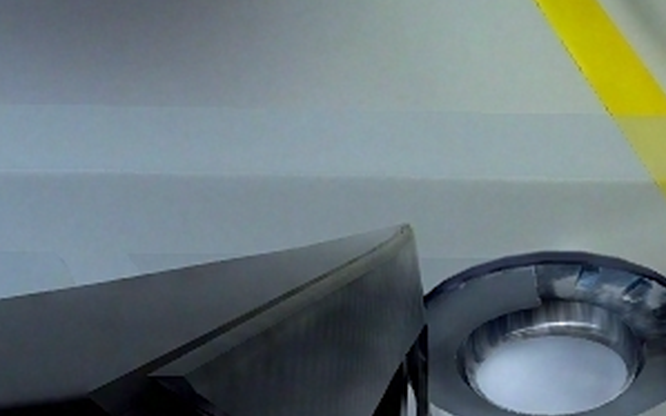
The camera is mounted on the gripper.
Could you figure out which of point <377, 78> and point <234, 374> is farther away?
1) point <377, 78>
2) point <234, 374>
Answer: 1)
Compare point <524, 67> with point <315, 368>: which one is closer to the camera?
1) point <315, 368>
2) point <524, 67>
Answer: 1)
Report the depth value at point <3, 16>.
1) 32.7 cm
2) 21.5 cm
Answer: 2)
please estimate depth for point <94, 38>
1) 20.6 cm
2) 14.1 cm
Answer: 1)
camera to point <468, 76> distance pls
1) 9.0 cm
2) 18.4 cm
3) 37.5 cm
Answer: 2)
